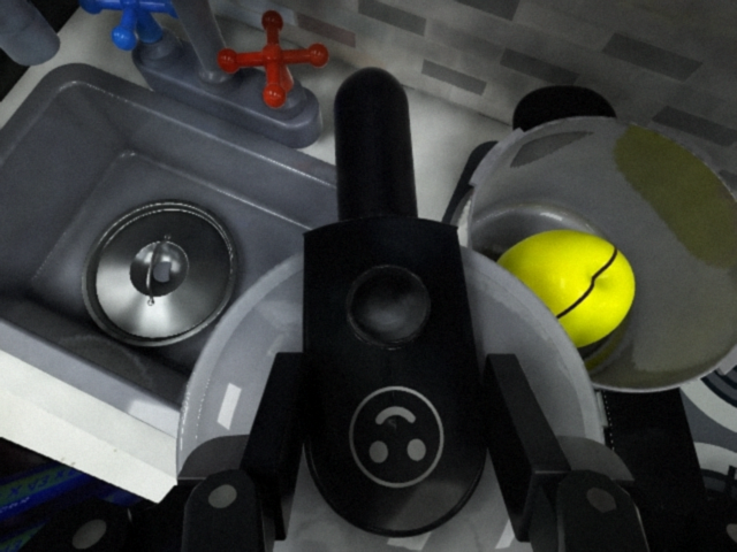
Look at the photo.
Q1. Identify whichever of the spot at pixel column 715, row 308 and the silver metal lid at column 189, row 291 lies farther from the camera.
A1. The silver metal lid at column 189, row 291.

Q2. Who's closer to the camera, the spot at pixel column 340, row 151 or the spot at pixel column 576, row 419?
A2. The spot at pixel column 576, row 419.

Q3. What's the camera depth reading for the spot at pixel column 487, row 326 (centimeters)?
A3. 12.8 cm.

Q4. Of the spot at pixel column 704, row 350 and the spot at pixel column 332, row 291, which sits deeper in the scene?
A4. The spot at pixel column 704, row 350.

